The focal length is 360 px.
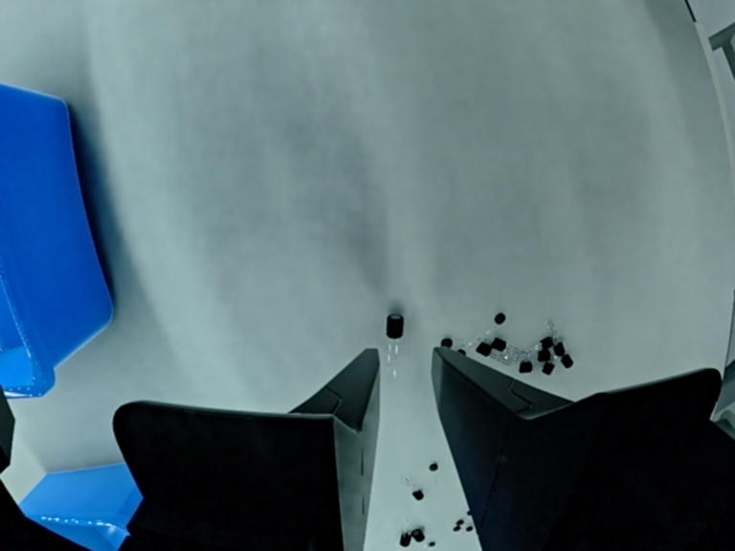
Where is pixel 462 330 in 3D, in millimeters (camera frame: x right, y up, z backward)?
(38, -22, -136)

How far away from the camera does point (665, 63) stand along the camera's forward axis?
106 millimetres

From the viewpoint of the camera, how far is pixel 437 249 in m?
0.127

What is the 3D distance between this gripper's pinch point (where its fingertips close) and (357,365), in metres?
0.026

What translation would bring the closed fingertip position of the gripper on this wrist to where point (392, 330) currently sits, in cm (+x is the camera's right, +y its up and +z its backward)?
(-0.2, 0.8, -2.0)

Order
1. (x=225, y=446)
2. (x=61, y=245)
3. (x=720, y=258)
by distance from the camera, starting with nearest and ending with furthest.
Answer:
(x=225, y=446)
(x=61, y=245)
(x=720, y=258)

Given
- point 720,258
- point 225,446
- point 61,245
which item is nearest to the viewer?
point 225,446

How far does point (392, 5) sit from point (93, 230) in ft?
0.494

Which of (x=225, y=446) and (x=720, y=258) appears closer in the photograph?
(x=225, y=446)

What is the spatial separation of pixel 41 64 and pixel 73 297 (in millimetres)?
120

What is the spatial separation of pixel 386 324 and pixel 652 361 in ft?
0.496

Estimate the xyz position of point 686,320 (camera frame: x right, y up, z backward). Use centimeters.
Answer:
(17.9, -2.5, -14.1)

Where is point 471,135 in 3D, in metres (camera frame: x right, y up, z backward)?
(0.037, 0.050, -0.117)

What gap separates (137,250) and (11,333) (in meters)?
0.120

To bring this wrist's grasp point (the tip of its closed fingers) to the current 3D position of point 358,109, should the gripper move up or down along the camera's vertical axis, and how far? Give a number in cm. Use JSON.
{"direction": "up", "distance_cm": 8.5}

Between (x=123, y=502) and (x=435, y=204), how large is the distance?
0.189 m

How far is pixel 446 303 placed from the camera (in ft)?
0.435

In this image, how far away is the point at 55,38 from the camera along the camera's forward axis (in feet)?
0.309

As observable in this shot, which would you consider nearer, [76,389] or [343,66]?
[343,66]

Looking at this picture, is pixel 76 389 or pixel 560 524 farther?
pixel 76 389

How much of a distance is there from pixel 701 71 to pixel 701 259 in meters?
0.104

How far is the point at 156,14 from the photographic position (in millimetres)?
98

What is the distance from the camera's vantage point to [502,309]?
134 millimetres

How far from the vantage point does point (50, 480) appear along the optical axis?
0.146 metres

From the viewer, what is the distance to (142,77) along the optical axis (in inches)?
4.14

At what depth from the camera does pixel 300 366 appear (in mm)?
138

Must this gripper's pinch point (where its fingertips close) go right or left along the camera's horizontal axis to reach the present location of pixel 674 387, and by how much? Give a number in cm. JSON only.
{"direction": "right", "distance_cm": 3.0}
